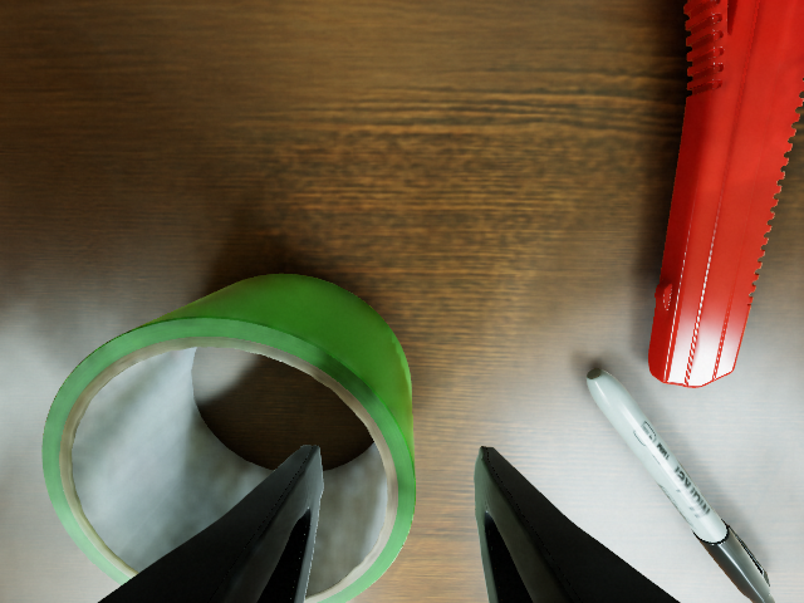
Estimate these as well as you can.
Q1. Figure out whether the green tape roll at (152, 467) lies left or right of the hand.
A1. left

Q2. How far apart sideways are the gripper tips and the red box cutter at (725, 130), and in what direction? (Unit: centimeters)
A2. 8.9 to the right

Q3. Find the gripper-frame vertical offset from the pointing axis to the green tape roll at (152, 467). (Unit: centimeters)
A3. 1.2 down

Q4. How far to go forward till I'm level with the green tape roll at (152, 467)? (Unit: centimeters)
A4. 1.1

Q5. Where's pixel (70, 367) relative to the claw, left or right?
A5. left

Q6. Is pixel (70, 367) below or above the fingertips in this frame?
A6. above

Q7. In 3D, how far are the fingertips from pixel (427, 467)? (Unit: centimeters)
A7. 5.4

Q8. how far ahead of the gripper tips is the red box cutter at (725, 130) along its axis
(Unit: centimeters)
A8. 3.3

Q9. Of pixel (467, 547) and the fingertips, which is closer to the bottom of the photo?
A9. pixel (467, 547)

